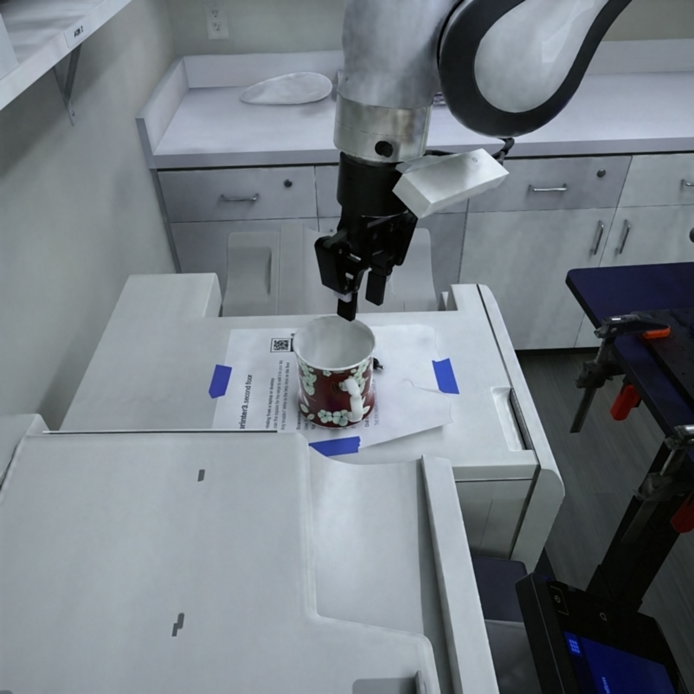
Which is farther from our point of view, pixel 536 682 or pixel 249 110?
pixel 249 110

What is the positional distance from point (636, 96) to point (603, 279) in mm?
1253

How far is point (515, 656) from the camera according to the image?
0.496 metres

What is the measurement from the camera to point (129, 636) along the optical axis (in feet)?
1.251

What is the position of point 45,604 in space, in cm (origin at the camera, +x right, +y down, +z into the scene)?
(-20.2, 17.2, 39.4)

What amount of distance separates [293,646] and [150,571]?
4.43 inches

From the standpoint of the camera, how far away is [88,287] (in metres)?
1.228

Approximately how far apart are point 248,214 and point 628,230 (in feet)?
3.768

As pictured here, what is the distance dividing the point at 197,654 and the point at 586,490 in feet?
5.397

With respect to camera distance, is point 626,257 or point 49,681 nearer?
point 49,681

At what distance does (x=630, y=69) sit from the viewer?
206.8cm

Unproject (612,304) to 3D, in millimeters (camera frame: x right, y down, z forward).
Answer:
(421, -67, 932)

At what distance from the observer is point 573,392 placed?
2091 millimetres

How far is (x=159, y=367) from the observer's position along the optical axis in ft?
2.485

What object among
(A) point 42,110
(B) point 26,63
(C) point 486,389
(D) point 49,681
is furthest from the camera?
(A) point 42,110

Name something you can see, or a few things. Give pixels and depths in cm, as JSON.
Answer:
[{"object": "drawer", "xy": [261, 191], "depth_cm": 170.1}, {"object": "red cup", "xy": [323, 366], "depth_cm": 72.2}]

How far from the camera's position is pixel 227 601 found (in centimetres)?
39.6

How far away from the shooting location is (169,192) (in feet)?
5.557
